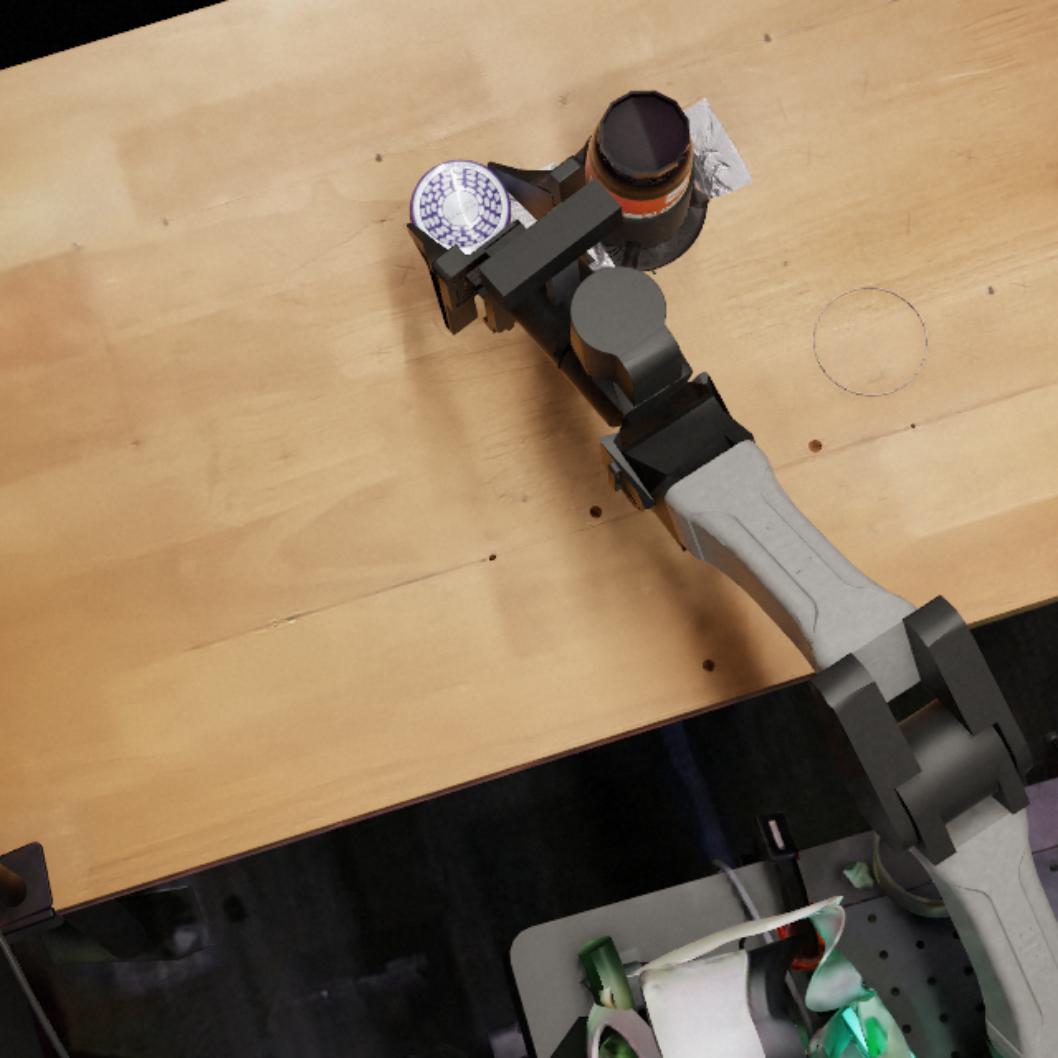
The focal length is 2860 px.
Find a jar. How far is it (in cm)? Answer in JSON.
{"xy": [637, 157], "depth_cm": 189.9}
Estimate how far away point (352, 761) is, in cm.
194.1
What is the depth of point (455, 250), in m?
1.768
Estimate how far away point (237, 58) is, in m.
2.060
